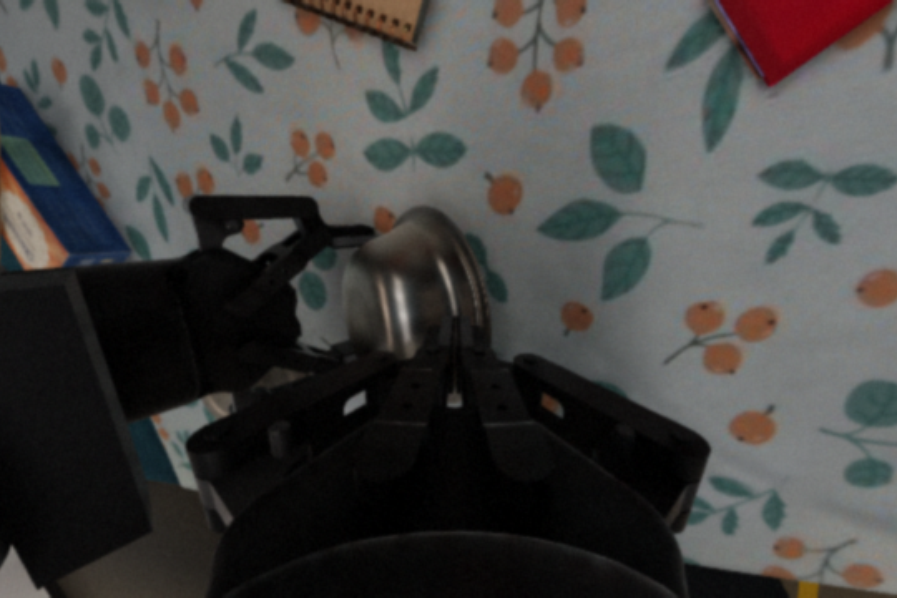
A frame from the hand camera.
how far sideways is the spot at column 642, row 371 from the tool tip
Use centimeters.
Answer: right: 13 cm
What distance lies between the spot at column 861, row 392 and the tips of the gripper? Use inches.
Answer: 10 in
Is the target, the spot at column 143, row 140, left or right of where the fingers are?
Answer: left
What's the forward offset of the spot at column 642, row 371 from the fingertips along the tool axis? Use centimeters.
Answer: 5 cm
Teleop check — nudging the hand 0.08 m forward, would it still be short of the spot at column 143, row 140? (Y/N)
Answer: Y
